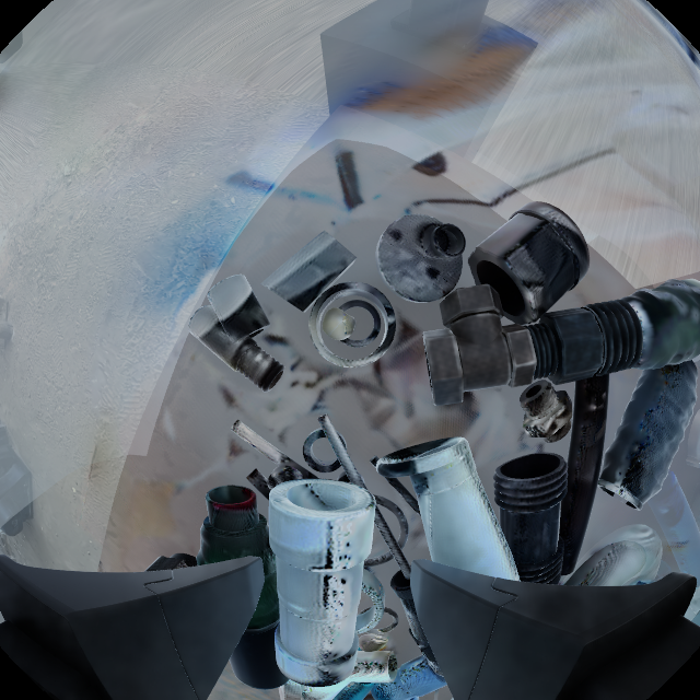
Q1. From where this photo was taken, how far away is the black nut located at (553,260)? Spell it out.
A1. ten centimetres

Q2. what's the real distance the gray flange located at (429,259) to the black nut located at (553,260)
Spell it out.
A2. five centimetres

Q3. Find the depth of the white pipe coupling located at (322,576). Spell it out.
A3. nine centimetres

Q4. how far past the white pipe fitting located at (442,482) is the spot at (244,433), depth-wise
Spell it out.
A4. three centimetres

